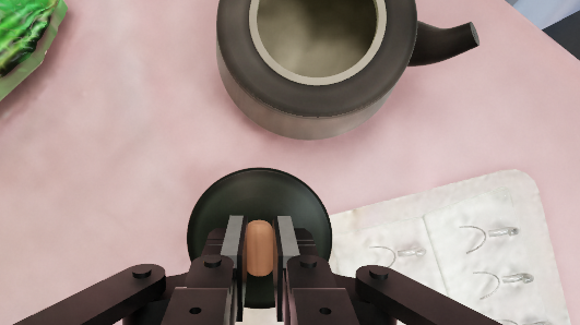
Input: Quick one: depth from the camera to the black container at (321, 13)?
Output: 224 mm
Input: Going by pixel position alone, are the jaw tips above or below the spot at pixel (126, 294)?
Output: above
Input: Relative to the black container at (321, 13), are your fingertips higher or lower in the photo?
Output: lower
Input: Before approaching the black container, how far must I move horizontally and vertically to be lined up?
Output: right 34 mm / up 95 mm
